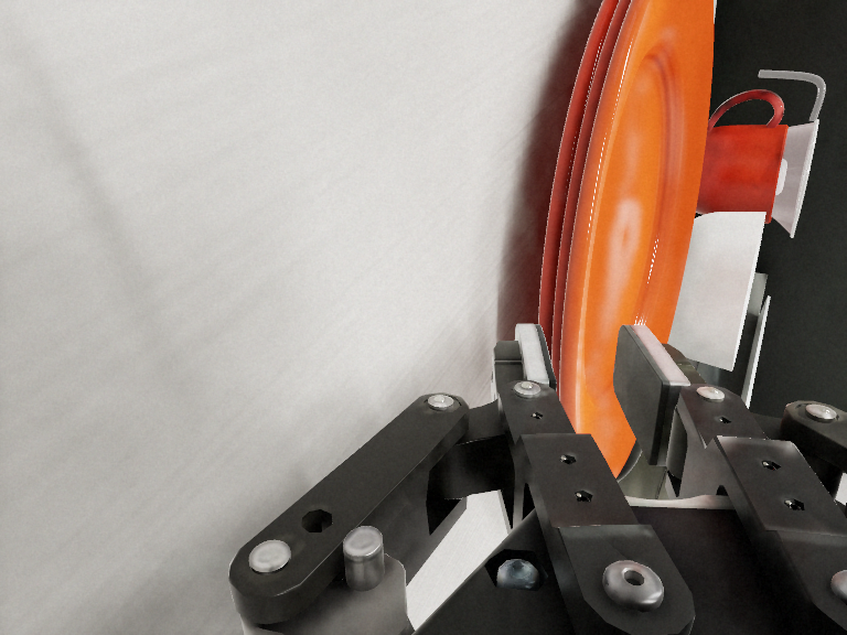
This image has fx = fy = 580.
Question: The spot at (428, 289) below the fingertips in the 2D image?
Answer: No.

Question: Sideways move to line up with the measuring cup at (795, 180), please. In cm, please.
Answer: I'd say 23.5 cm right.

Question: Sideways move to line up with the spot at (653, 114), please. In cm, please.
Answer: I'd say 6.7 cm right.

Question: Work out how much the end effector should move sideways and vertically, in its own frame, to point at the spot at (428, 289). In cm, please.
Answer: Move the gripper 4.3 cm left and 1.7 cm up.

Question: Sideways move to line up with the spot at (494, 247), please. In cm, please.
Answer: I'd say 2.1 cm left.

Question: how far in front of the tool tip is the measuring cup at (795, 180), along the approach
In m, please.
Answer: 0.339 m more.

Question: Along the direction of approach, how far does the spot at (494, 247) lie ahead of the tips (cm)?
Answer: 4.8 cm or so.

